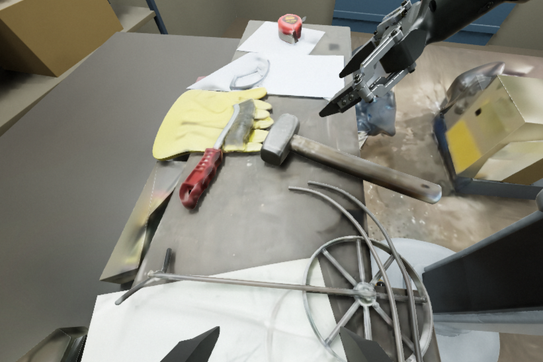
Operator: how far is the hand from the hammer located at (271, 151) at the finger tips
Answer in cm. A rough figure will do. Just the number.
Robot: 26
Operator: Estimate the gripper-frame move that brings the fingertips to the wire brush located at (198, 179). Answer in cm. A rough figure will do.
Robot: left 14; up 15; forward 16
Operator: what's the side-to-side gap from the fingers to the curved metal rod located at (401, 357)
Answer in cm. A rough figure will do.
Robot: right 13
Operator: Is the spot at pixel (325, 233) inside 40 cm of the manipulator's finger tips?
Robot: yep
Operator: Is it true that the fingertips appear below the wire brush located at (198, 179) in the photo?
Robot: yep
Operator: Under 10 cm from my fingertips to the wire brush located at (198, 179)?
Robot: nope
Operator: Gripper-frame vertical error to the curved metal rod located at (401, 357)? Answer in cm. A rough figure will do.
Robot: down 6
